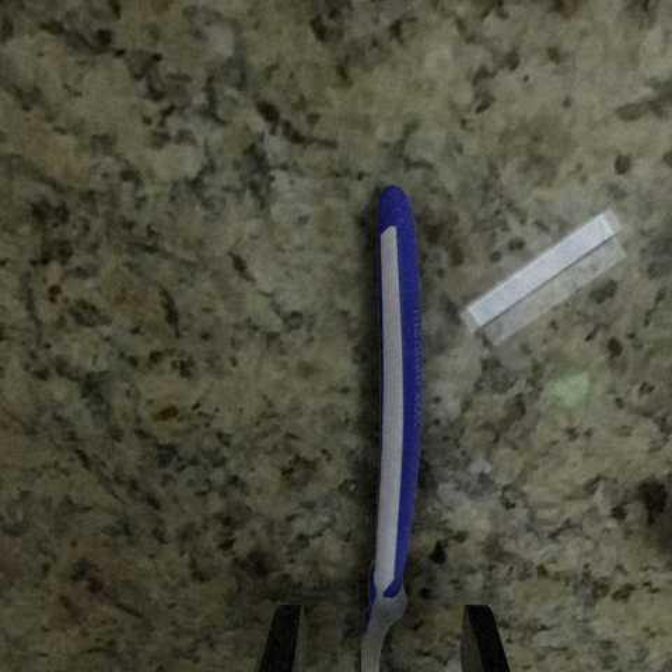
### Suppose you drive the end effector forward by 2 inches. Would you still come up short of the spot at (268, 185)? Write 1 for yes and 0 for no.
0

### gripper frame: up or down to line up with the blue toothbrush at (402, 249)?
The gripper should go up.

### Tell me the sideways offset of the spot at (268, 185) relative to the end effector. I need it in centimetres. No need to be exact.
Probably 3 centimetres to the left.

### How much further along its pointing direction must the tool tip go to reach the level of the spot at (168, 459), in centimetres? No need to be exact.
2 centimetres.

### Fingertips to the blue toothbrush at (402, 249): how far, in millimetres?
Approximately 98 millimetres.

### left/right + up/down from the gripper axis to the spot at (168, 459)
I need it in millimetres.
It's 64 millimetres to the left and 36 millimetres up in the gripper's frame.

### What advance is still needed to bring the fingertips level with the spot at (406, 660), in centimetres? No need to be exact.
Around 1 centimetre forward.

